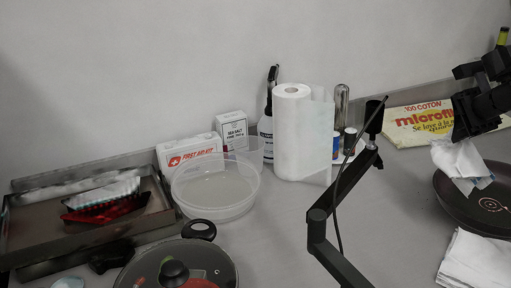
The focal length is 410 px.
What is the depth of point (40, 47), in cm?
104.5
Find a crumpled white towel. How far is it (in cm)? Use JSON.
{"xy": [472, 168], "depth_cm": 92.0}
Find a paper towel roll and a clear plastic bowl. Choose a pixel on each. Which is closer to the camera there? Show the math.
Paper towel roll: pixel (312, 111), depth ≈ 113.1 cm
Clear plastic bowl: pixel (215, 179), depth ≈ 125.2 cm
Comparison: 113.1 < 125.2
Answer: paper towel roll
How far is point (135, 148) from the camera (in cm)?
127.8
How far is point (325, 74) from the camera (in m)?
1.43
